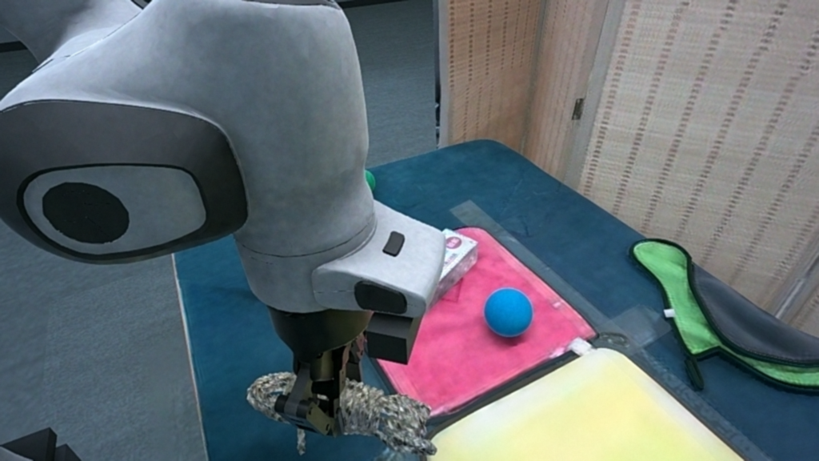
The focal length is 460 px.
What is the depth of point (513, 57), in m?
1.187
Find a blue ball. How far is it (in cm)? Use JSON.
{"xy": [509, 305], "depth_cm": 56.4}
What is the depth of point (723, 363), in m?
0.565
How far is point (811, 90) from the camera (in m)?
0.765
